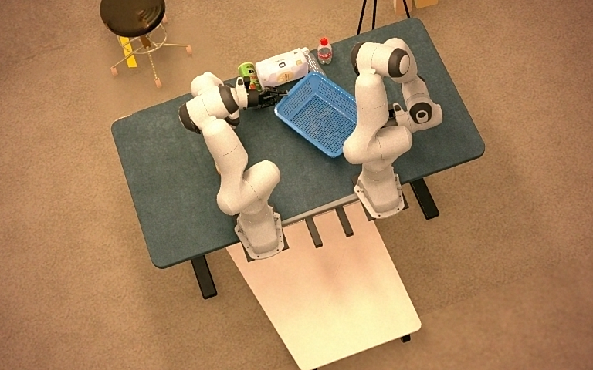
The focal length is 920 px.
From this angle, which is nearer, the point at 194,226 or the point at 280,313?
the point at 194,226

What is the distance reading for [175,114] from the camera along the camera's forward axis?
3893mm

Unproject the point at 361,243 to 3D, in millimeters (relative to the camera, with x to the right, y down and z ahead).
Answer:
(296, 268, 4194)

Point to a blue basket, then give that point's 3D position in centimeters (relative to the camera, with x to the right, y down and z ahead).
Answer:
[315, 78], at (7.9, -44.4, 383.3)

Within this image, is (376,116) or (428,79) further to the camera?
(428,79)

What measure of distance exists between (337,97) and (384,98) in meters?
0.590

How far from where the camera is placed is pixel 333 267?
4.155 metres

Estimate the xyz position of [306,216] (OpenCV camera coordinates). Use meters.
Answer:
(0.041, 0.124, 3.663)

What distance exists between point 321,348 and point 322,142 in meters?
0.907

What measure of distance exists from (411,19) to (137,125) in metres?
1.267

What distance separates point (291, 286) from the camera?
13.541 feet

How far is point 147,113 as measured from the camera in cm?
390.3

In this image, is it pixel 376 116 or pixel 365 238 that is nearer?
pixel 376 116

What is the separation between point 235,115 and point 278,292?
0.929 meters

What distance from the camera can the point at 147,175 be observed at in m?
3.778

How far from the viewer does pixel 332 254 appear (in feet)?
13.715

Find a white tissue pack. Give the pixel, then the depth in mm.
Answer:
[286,67], 3836 mm

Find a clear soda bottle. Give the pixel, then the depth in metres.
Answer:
(323,57), 3.898 metres

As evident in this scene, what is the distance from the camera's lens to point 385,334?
4009mm

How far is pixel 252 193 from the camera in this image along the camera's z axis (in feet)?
10.831
